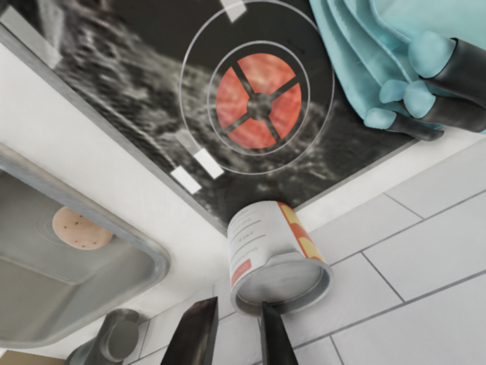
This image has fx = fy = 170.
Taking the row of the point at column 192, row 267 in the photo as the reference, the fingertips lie below it.
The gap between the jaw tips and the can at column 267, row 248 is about 1.7 inches.
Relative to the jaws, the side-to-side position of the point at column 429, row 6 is 3.2 inches right.
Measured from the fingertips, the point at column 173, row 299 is 5.4 inches away.
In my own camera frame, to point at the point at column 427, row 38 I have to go up.
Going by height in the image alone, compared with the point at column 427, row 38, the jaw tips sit lower.
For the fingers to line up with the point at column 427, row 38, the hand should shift 2.9 inches right.
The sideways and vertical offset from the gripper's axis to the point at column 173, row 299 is 3.1 inches left and 3.4 inches down.
